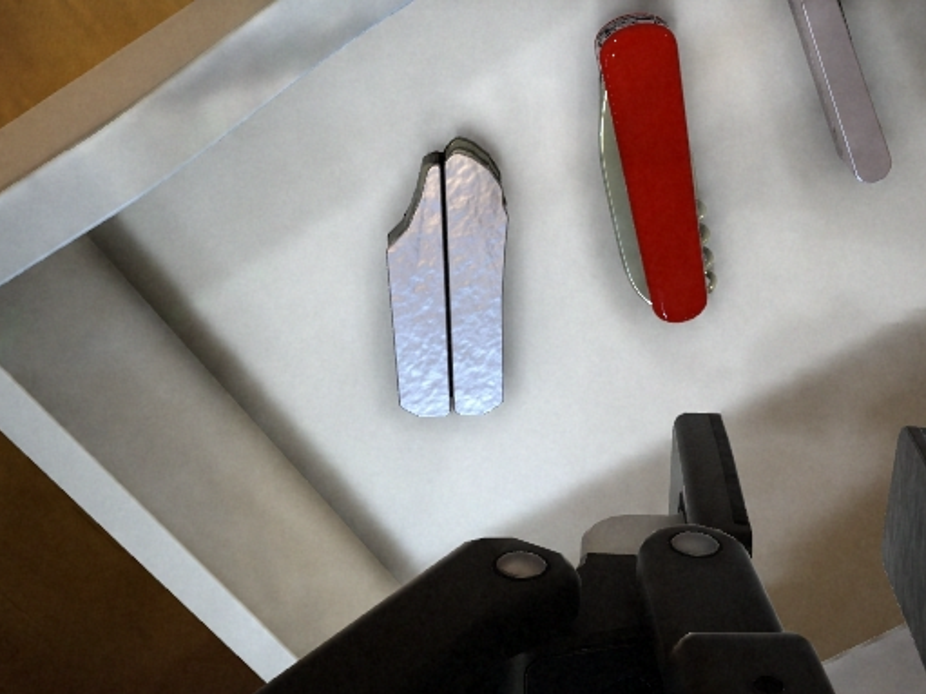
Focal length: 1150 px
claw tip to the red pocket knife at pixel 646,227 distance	0.171 m
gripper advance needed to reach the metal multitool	0.169 m
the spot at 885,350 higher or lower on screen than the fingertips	Higher
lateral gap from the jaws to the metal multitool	Left: 0.077 m
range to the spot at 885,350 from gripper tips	0.222 m
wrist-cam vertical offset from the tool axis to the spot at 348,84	Up: 0.037 m
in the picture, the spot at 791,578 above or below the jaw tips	Below
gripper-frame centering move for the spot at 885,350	Right: 0.062 m / down: 0.051 m
